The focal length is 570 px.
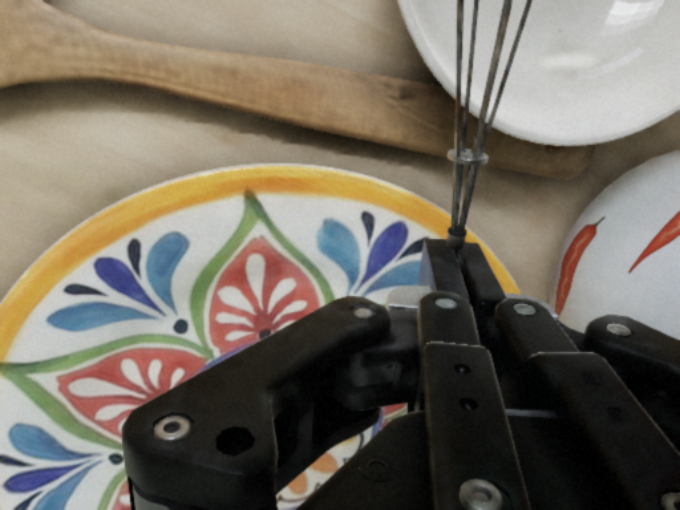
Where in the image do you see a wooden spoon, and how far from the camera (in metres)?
[292, 89], 0.215 metres

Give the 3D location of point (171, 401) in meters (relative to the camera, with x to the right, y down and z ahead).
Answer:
(-0.026, 0.023, 0.090)

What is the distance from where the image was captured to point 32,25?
0.628ft

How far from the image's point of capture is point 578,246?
0.863ft

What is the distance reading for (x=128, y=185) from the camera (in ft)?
0.760

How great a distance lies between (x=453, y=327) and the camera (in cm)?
11.5

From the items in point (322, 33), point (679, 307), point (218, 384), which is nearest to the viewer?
point (218, 384)

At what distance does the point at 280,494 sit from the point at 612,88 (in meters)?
0.243

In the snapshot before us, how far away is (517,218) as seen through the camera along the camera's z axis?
0.270 metres

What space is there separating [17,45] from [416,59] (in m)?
0.146

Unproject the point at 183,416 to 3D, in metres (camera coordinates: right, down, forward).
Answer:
(-0.024, 0.025, 0.088)

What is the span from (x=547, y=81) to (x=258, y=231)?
0.130m

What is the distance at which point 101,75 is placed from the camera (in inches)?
7.88

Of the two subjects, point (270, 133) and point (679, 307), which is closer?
point (679, 307)

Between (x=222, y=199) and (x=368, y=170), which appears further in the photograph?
(x=368, y=170)

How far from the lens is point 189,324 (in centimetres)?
25.1

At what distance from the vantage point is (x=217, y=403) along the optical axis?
90 mm

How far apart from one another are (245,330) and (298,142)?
8.6cm

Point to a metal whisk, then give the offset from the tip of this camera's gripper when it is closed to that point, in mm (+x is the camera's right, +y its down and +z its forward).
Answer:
[466, 158], offset (1, -29, -25)
